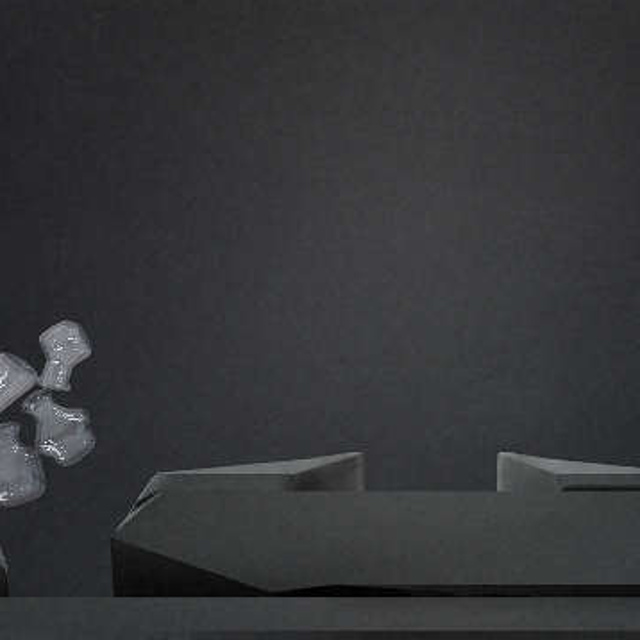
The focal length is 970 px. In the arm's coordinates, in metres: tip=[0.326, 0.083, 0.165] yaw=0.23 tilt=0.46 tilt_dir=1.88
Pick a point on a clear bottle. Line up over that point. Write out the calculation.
Clear bottle: pixel (13, 483)
Where the gripper would land: (445, 489)
Error right in the picture ≈ -0.129 m
Error up in the picture ≈ 0.001 m
Picture right, in the arm's axes = (cos(yaw), sin(yaw)) = (cos(0.23), sin(0.23)) = (0.974, 0.228)
Picture up, in the arm's axes = (-sin(yaw), cos(yaw)) = (-0.228, 0.974)
Move = error right × picture right + error up × picture up = -0.129 × (0.974, 0.228) + 0.001 × (-0.228, 0.974) = (-0.126, -0.028) m
Target = tip + move = (0.326, 0.083) + (-0.126, -0.028) = (0.200, 0.055) m
Distance to move = √((-0.126)² + (-0.028)²) = 0.129 m
Already lined up (within 0.02 m)? 0.129 ≥ 0.02, so no
